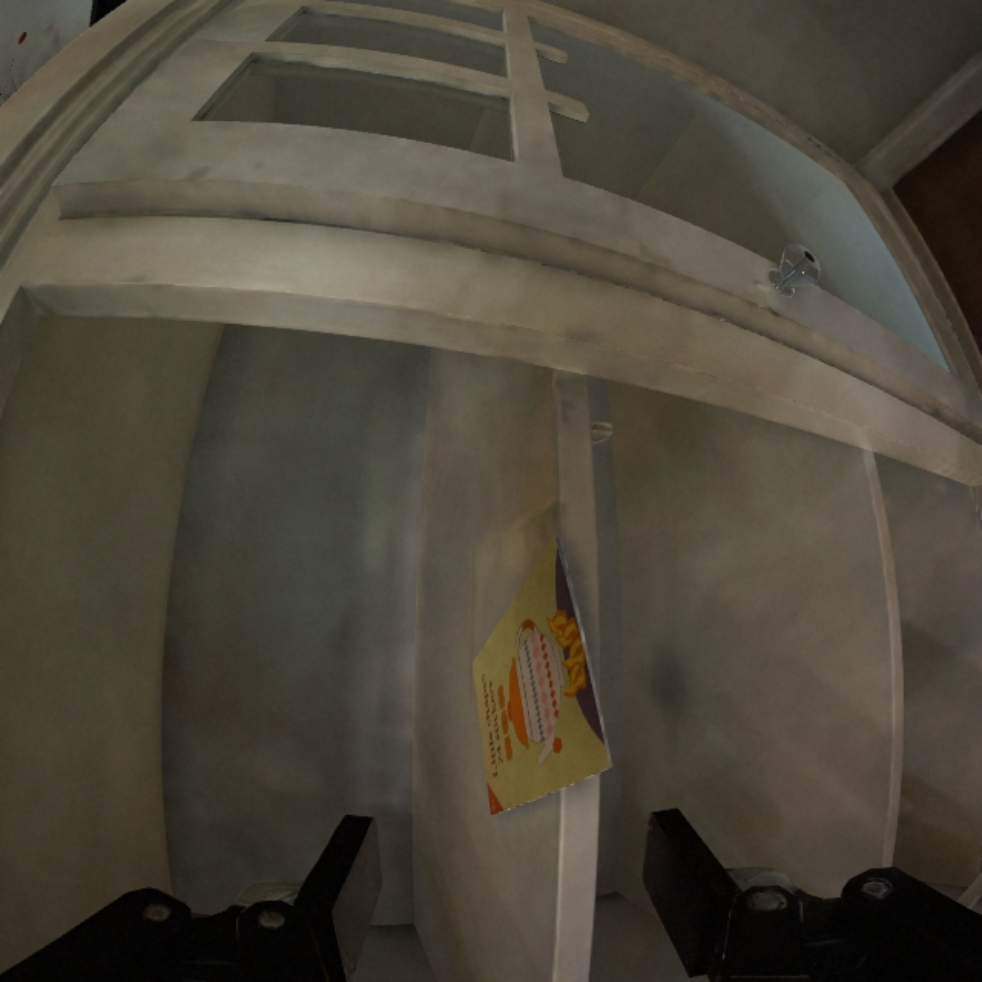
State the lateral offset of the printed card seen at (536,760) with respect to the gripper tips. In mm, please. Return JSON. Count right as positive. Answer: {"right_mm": 16}
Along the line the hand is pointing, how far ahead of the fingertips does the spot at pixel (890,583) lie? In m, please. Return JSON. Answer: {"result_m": 0.199}
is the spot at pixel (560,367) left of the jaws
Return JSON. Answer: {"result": false}
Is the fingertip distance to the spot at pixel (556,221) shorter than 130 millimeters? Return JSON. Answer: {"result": false}
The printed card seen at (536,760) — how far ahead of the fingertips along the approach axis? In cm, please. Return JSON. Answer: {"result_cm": 11.7}
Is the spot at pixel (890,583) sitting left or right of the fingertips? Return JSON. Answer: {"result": "right"}
